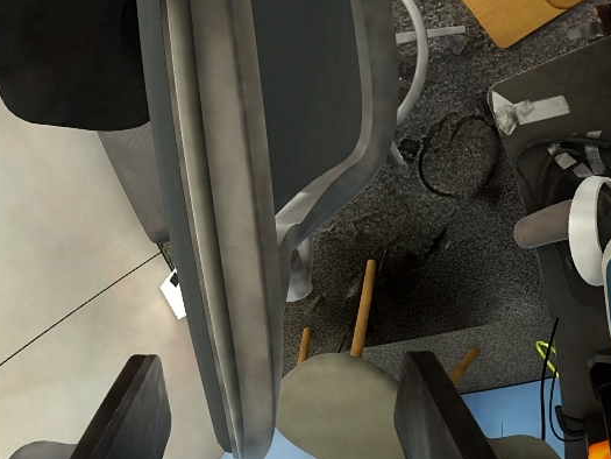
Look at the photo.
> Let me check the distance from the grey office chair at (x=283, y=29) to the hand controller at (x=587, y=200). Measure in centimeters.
26.3
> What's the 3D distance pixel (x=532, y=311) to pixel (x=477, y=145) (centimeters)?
58.8
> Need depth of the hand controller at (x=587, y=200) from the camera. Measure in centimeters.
26.8
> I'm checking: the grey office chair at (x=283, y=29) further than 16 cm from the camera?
yes
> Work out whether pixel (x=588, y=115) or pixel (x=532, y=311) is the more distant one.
pixel (x=532, y=311)
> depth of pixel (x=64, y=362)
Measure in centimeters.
117.0
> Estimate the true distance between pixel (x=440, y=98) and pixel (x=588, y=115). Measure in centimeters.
77.4
